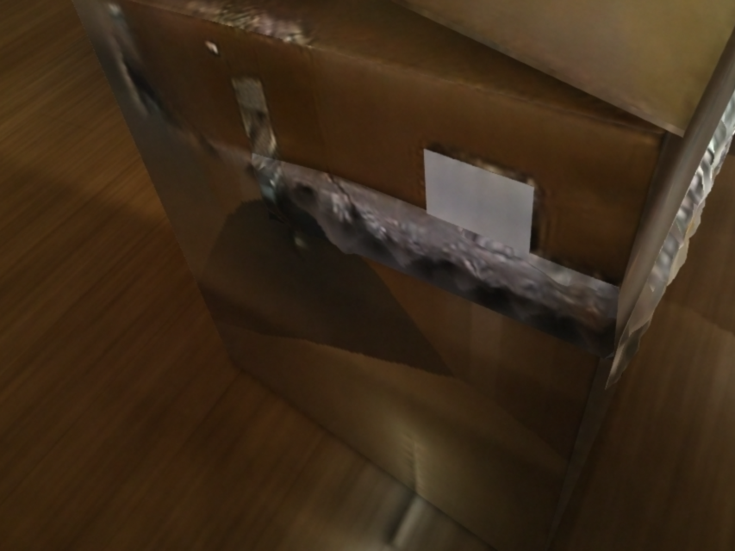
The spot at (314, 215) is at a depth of 599 millimeters.
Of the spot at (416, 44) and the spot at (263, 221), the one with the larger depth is the spot at (263, 221).
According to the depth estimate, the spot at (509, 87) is 385 millimeters from the camera.
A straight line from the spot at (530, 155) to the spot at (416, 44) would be 113 millimeters long.
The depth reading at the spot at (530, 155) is 400 millimeters.
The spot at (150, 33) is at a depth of 600 millimeters.
